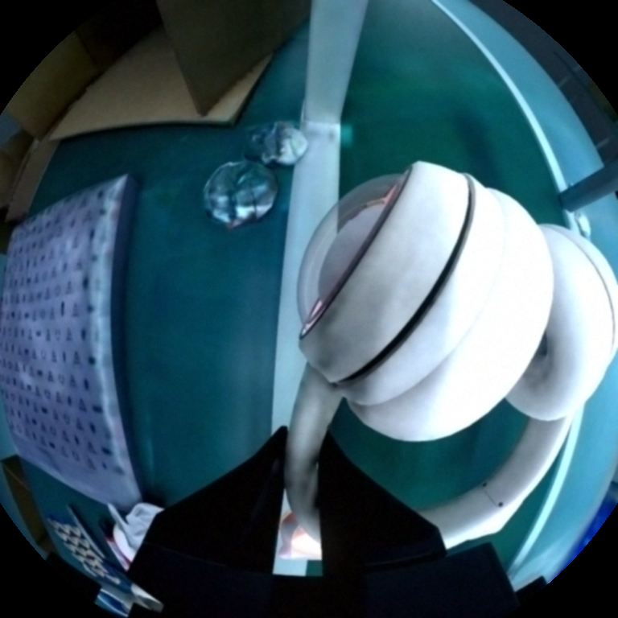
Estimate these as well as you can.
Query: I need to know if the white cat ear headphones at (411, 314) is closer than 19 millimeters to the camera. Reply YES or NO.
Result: NO
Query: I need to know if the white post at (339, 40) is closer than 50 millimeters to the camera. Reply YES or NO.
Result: NO
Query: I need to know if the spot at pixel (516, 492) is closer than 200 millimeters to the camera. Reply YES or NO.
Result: YES
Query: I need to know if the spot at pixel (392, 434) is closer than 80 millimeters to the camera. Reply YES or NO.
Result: YES
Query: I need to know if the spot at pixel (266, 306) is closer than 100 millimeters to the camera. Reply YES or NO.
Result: NO
